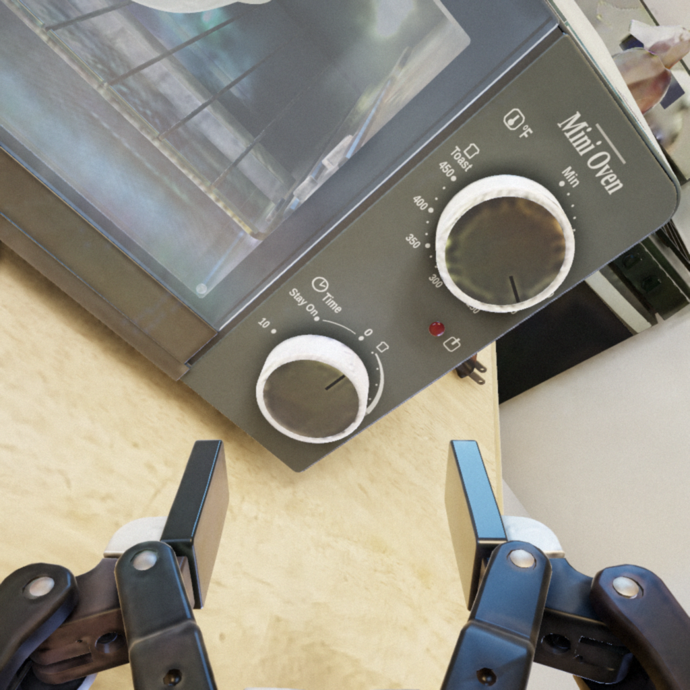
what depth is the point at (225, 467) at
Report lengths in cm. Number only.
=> 16.6
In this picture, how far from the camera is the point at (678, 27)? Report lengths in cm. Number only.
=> 139.4
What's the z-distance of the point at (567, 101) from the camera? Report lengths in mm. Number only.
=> 186
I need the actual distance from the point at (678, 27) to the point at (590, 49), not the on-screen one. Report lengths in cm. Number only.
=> 148.6
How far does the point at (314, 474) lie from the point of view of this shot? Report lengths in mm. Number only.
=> 319
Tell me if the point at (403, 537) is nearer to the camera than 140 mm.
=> No
